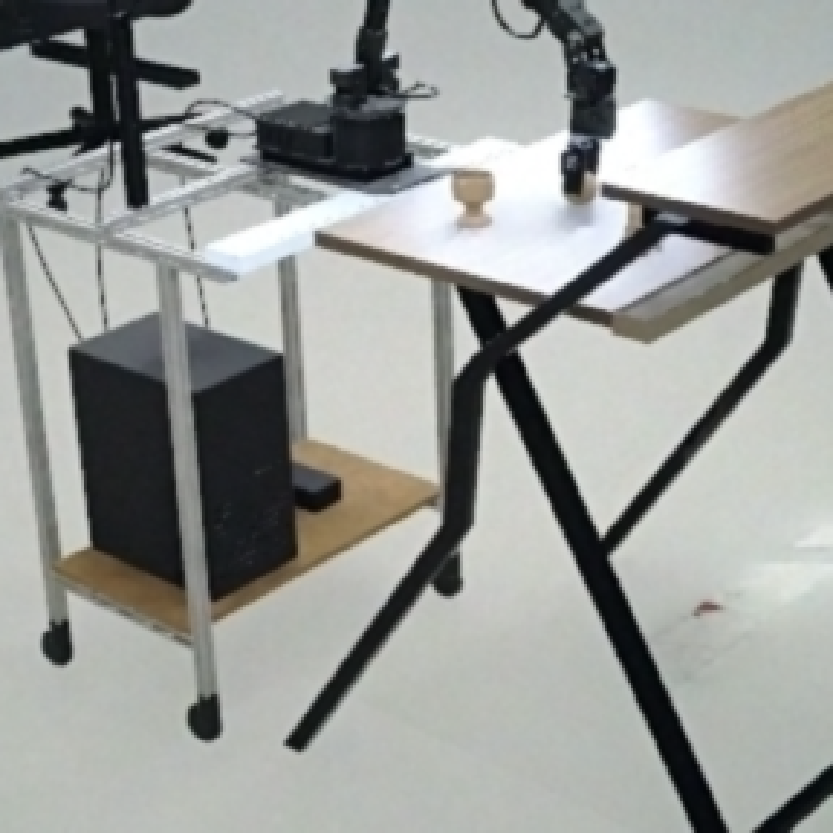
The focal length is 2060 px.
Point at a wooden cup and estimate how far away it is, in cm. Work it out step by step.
Location: (478, 192)
Edges: (472, 167), (472, 228)
Size in the image = 228 - 167 = 61 px
True size ~ 7.1 cm
Depth = focal length * true size / size in the image = 2060 * 7.1 / 61 = 239.8 cm
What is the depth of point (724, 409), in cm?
282.3
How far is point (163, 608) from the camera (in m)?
2.663
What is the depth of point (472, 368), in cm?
219.3
